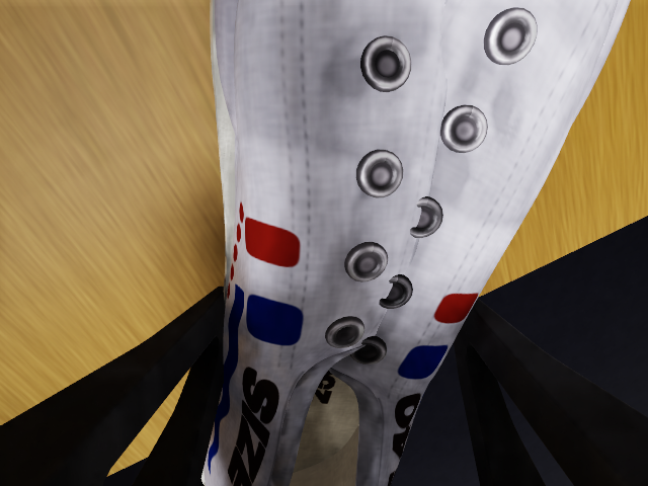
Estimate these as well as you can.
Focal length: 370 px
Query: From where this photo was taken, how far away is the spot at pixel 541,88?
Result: 7.1 cm, roughly.
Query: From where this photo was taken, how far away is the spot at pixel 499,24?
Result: 6.3 cm, roughly.
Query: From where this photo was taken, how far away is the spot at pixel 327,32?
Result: 6.1 cm, roughly.
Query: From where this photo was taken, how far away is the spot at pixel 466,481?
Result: 150.2 cm, roughly.
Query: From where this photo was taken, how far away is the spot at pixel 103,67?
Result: 12.4 cm, roughly.
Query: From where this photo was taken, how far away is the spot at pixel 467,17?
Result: 6.4 cm, roughly.
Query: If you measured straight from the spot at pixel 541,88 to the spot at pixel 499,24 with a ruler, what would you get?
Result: I get 1.6 cm.
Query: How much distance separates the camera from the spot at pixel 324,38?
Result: Roughly 6.2 cm from the viewpoint.
